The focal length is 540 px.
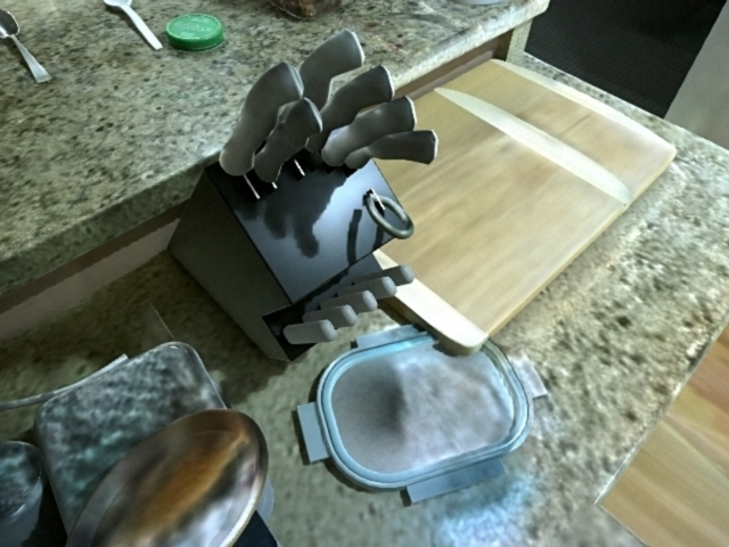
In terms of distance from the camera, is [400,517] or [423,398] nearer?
[400,517]

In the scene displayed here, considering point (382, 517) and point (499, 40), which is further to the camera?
point (499, 40)

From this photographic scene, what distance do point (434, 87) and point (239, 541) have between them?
678 mm

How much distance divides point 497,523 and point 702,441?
1252 mm

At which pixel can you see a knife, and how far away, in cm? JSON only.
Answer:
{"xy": [287, 144], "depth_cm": 35.2}

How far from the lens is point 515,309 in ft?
1.839

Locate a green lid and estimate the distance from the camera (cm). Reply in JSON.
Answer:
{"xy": [196, 41], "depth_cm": 67.1}

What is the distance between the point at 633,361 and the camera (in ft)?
1.797

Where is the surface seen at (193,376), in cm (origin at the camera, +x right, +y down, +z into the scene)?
(-13.1, 7.9, 41.9)

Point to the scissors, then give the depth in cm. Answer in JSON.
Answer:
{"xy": [373, 202], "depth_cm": 42.6}

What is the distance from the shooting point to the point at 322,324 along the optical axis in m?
0.405

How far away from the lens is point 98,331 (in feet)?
1.805

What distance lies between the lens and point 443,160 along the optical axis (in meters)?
0.709

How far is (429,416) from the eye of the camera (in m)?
0.500

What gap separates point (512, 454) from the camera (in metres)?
0.483

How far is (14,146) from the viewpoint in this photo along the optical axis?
555 mm

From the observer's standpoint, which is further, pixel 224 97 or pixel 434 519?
pixel 224 97

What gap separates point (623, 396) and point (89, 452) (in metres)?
0.464

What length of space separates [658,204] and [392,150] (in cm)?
50.2

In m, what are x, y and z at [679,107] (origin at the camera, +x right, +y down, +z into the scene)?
(1.124, -0.591, 1.919)
